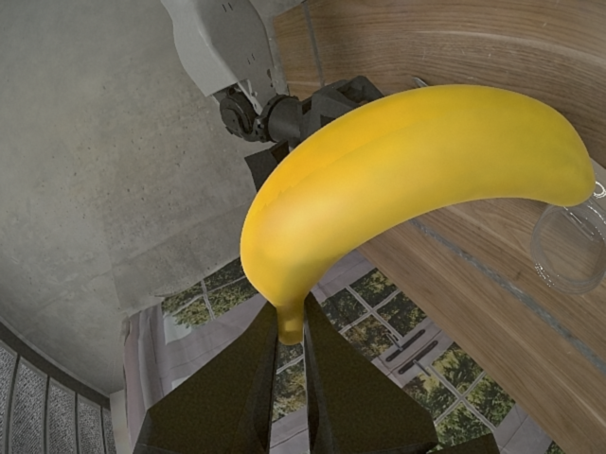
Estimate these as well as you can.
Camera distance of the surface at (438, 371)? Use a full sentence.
From where the picture was taken, the surface at (438, 371) is about 19.5 in away.
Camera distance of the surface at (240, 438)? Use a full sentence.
From where the picture was taken, the surface at (240, 438) is about 1.5 in away.
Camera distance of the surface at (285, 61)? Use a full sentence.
From where the picture was taken, the surface at (285, 61) is about 27.2 in away.
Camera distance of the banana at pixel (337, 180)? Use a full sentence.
From where the picture was taken, the banana at pixel (337, 180) is about 2.2 in away.
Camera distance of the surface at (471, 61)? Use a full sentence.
From where the picture was taken, the surface at (471, 61) is about 9.7 in away.
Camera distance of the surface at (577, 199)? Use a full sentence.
From where the picture was taken, the surface at (577, 199) is about 2.5 in away.
